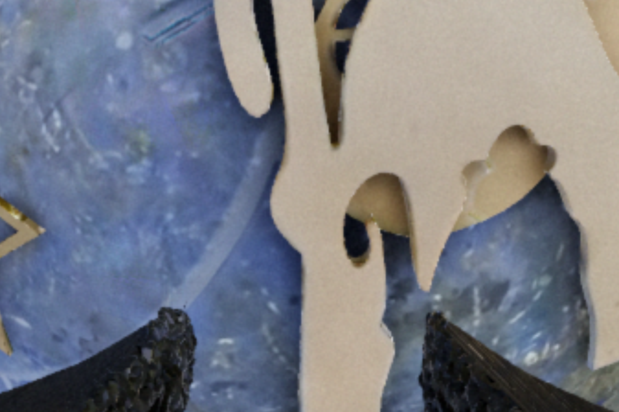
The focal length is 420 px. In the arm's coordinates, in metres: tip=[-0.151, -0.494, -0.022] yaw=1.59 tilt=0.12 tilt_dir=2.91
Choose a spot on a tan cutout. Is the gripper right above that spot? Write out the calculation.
Tan cutout: pixel (436, 41)
Where the gripper would land: (305, 256)
Offset right in the image ~ 0.039 m
Offset up in the image ~ 0.070 m
Image right, in the arm's axes = (cos(yaw), sin(yaw)) = (cos(1.59), sin(1.59)) = (-0.019, 1.000)
Image up, in the arm's axes = (-sin(yaw), cos(yaw)) = (-1.000, -0.019)
Move = offset right * image right + offset up * image up = 0.039 * (-0.019, 1.000) + 0.070 * (-1.000, -0.019) = (-0.071, 0.038) m
Goal = tip + move = (-0.151, -0.494) + (-0.071, 0.038) = (-0.222, -0.456) m
Length of the move = sqrt((-0.071)**2 + 0.038**2) = 0.081 m
Lined up (within 0.02 m)? 0.081 >= 0.02, so no
